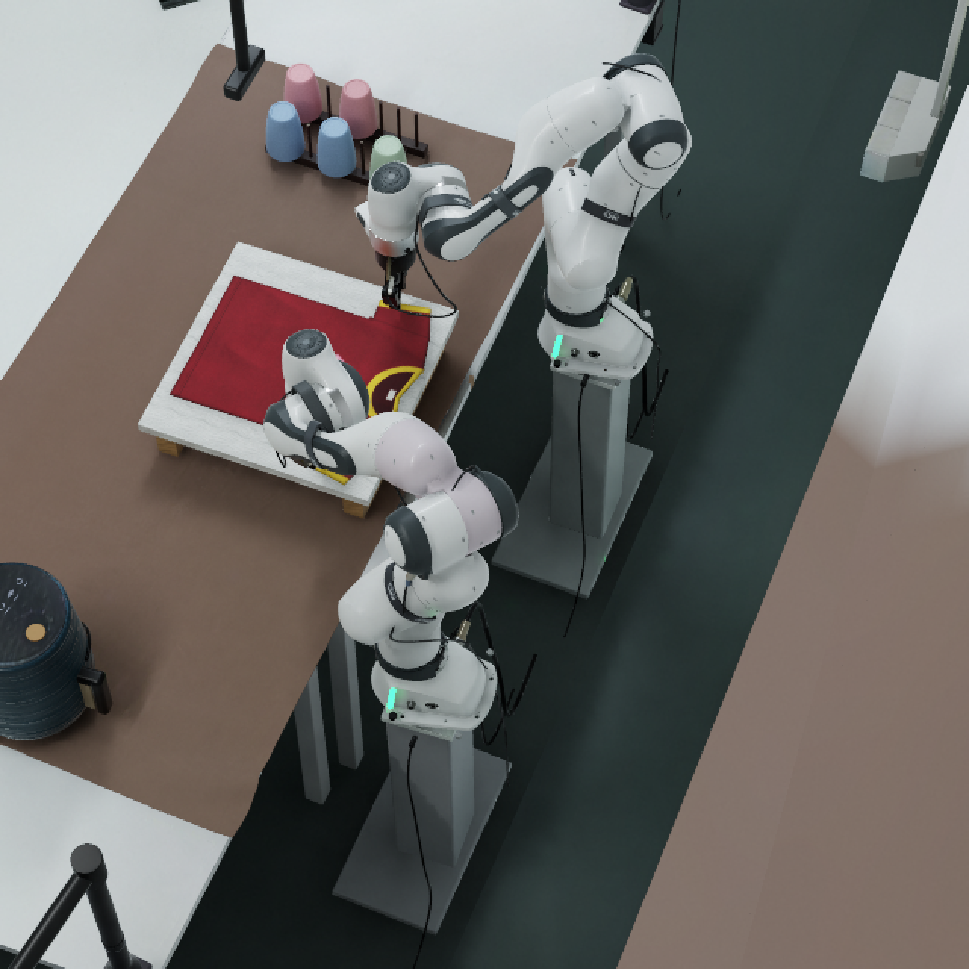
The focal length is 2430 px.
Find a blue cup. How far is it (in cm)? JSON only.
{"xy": [344, 155], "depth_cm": 478.7}
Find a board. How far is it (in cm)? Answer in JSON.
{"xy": [191, 427], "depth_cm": 441.7}
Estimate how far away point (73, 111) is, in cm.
494.6
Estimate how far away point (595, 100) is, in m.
4.147
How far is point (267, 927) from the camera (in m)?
4.817
